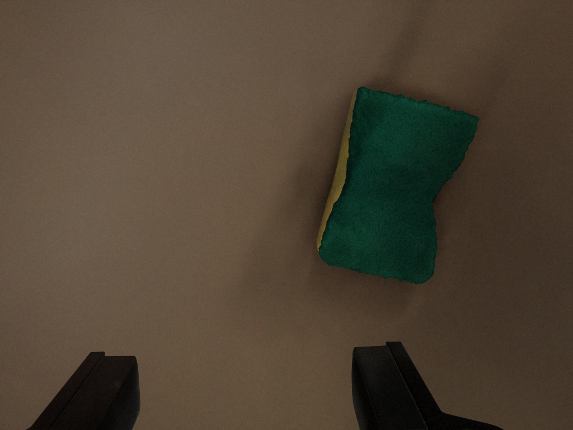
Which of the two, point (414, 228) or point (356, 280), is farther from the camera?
point (356, 280)

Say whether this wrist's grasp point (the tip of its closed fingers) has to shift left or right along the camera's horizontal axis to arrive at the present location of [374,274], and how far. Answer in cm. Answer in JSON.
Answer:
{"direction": "right", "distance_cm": 6.3}

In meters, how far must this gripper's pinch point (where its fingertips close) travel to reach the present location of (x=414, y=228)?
0.149

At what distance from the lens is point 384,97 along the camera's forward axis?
0.264 m

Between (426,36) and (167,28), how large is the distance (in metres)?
0.149

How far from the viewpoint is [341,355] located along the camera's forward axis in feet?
1.078

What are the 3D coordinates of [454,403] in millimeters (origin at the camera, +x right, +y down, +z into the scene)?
(114, 128, 338)

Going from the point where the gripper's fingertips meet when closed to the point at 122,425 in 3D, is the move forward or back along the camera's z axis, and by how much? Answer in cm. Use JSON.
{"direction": "back", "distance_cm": 3.6}

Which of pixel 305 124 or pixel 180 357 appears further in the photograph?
pixel 180 357

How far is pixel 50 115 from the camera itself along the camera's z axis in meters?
0.292

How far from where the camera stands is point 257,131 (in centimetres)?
29.7

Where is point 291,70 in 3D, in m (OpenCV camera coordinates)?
(0.003, -0.084, 0.291)

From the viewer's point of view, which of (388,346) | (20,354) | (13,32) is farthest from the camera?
(20,354)

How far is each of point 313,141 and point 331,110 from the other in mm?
21

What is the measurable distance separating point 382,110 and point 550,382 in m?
0.223

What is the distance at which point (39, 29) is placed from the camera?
28.2 cm

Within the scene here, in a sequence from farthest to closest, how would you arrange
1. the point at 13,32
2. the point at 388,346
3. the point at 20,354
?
1. the point at 20,354
2. the point at 13,32
3. the point at 388,346

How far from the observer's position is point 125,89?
0.290 meters

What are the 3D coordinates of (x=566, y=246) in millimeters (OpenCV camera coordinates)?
(177, 20, 318)

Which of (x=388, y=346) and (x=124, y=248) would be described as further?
(x=124, y=248)

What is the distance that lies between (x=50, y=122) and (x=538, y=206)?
0.300 m

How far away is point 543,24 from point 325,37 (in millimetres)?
127

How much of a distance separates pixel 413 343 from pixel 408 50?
18.4 cm

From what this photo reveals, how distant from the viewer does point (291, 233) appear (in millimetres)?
311

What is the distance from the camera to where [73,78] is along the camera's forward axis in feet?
0.945

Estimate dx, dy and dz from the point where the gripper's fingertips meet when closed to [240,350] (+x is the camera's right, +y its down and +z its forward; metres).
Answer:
(-0.017, 0.038, 0.155)

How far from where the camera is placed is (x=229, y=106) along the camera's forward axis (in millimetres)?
294
